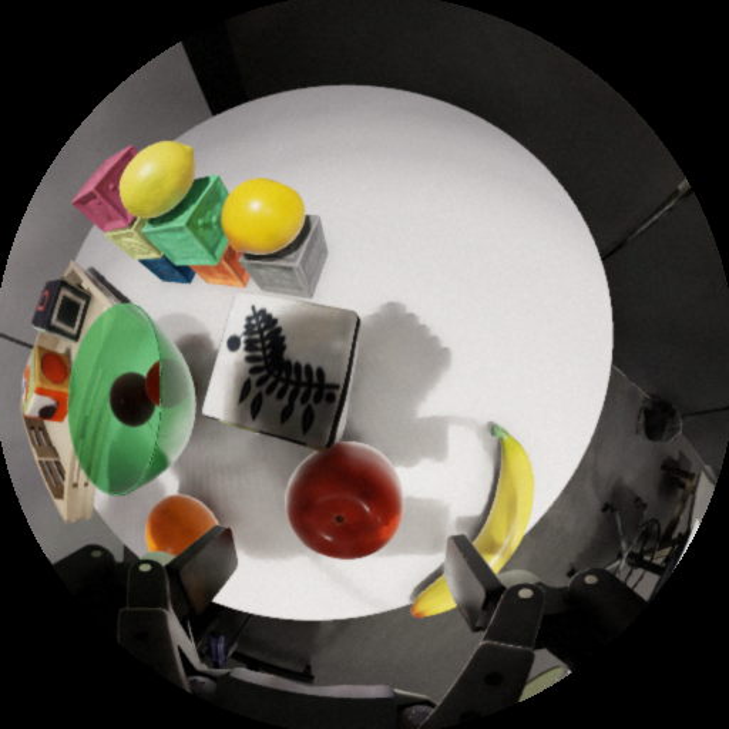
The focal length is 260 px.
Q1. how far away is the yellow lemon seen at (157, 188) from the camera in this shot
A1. 3.7 inches

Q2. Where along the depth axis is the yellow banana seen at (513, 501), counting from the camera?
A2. 6.1 inches

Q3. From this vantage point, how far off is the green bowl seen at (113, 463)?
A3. 5.5 inches

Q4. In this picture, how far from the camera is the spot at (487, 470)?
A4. 7.5 inches

